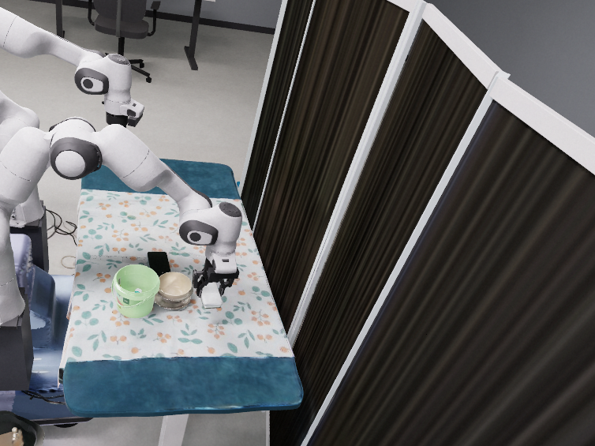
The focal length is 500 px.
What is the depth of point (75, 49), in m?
1.660
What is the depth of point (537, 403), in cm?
75.4
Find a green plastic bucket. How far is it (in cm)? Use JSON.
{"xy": [124, 295], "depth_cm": 156.9}
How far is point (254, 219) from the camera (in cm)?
319.0
